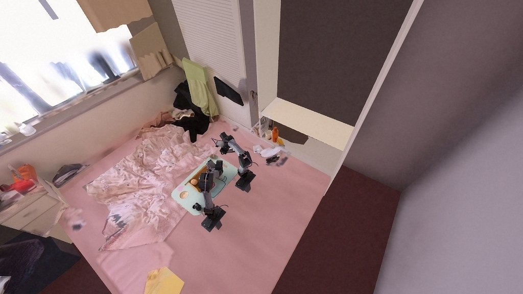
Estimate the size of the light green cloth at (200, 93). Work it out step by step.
Physical size ≈ 73.2 cm
Edge pixels: (192, 61), (207, 115)
Apparent size = √((207 - 192)² + (115 - 61)²) = 56 px
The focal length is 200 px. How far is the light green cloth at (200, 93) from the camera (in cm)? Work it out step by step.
Depth = focal length · physical size / apparent size = 200 · 73.2 / 56 = 261.4 cm
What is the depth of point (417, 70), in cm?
160.9
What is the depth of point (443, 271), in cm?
117.2
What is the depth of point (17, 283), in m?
1.743
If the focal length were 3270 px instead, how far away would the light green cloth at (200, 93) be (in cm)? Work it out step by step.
Depth = focal length · physical size / apparent size = 3270 · 73.2 / 56 = 4274.4 cm
